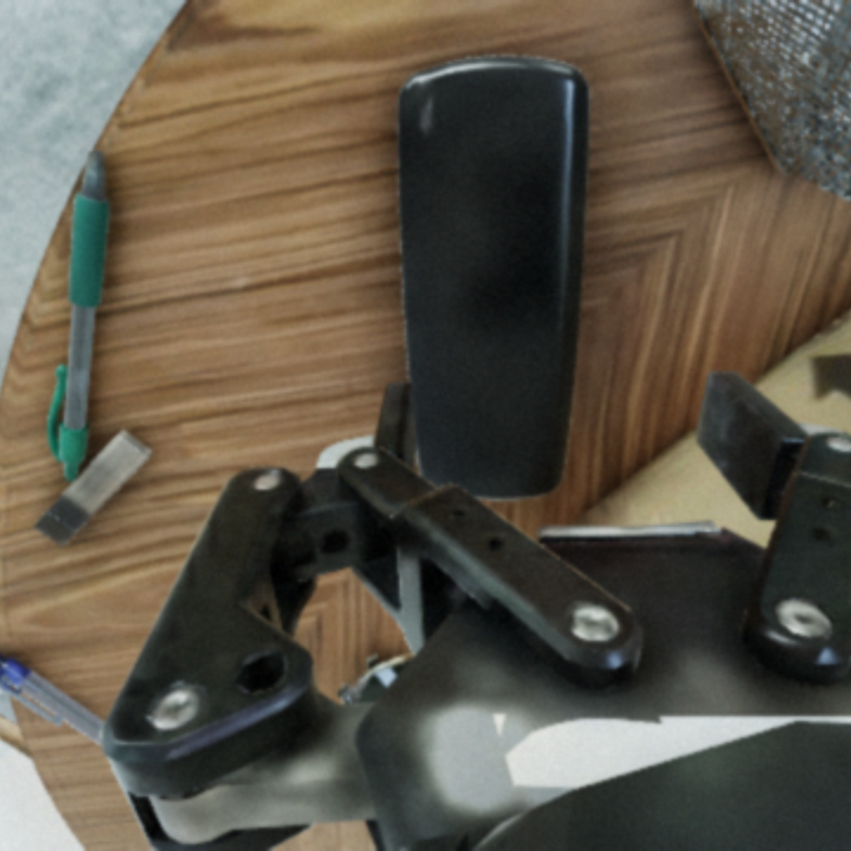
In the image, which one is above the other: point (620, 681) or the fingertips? the fingertips
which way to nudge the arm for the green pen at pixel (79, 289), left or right left
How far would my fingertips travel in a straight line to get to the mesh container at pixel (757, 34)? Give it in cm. 10.9cm
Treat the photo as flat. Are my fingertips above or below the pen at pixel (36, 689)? above
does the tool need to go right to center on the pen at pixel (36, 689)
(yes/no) no
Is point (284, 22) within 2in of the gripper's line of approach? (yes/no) no
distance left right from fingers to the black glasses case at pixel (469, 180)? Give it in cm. left 2.3cm
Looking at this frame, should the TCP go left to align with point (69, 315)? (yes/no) yes
